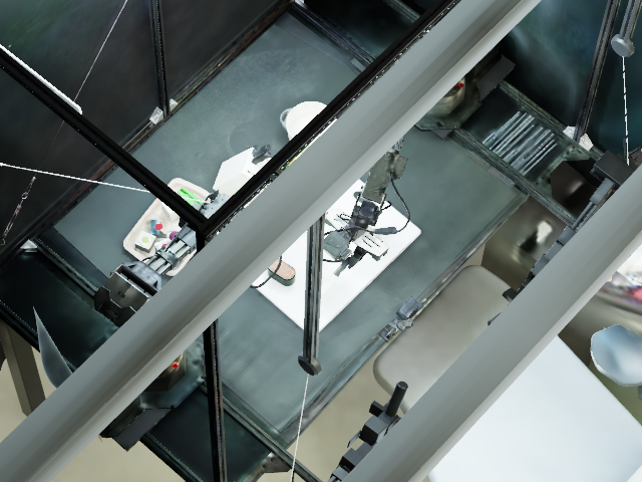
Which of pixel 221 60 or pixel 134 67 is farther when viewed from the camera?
pixel 221 60

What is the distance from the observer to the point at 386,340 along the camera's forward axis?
431.7 cm

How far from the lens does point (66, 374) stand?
401.8cm

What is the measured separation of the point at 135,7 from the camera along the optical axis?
4.12 m

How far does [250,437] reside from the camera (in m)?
4.21

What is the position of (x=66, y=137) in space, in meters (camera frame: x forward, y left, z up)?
(4.249, 0.551, 0.225)

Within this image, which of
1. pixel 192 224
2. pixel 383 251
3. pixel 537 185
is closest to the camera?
pixel 192 224

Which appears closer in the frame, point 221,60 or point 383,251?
point 383,251

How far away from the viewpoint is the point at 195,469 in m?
4.18

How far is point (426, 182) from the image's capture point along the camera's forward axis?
4503 mm

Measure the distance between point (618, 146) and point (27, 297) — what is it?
1391mm

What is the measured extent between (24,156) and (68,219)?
324mm

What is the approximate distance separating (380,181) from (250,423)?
589mm

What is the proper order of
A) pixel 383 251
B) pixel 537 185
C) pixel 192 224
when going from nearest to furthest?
pixel 192 224 → pixel 383 251 → pixel 537 185

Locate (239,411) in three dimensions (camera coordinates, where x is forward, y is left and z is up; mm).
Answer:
(4218, 176, -366)

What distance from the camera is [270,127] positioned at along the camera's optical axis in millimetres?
4560

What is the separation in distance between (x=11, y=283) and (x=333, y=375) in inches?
29.43

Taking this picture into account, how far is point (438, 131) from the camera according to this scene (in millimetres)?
4536

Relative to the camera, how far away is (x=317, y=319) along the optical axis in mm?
3373

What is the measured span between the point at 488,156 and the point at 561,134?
189mm

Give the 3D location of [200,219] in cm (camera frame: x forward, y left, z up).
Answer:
(300.1, 18.5, 3.3)

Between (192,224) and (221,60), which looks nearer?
(192,224)

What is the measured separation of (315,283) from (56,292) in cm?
127.1
